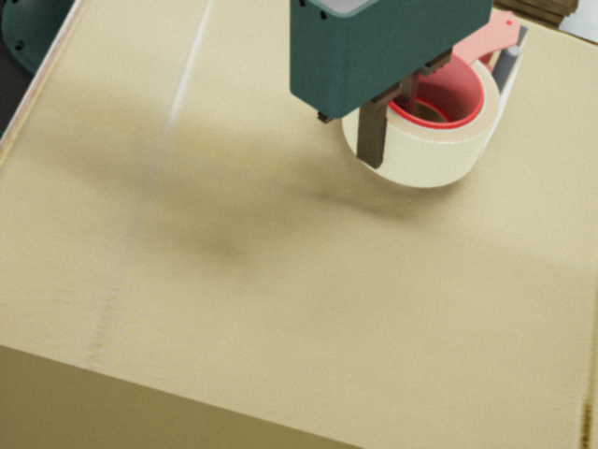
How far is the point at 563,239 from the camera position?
2.741 ft

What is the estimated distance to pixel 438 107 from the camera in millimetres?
854

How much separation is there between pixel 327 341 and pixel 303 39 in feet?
0.623

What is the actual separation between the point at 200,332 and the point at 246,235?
8.0cm

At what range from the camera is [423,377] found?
2.438 ft

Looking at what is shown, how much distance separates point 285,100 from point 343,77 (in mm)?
175

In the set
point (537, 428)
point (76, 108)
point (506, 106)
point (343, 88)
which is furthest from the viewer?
point (506, 106)

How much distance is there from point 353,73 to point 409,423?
0.702 feet

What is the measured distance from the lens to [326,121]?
70.1cm

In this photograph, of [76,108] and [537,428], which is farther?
[76,108]

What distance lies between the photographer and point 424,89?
2.784ft

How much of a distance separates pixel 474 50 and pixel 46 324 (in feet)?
1.133

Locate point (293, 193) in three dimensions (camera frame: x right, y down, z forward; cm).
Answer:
(-0.3, -2.1, 80.1)

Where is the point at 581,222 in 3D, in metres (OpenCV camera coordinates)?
(0.201, -0.002, 0.849)

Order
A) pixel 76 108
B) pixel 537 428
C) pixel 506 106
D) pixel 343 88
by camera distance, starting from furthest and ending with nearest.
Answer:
pixel 506 106 > pixel 76 108 > pixel 537 428 > pixel 343 88

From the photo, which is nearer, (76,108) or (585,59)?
(76,108)

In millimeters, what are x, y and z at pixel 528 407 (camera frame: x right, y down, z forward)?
(144, 115, 749)

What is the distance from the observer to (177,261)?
2.455 ft

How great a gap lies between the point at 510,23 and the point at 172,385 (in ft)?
1.172

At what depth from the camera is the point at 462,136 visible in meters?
0.777

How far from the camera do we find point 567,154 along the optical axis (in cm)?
88.4

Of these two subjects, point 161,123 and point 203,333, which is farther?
point 161,123

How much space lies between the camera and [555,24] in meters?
1.136
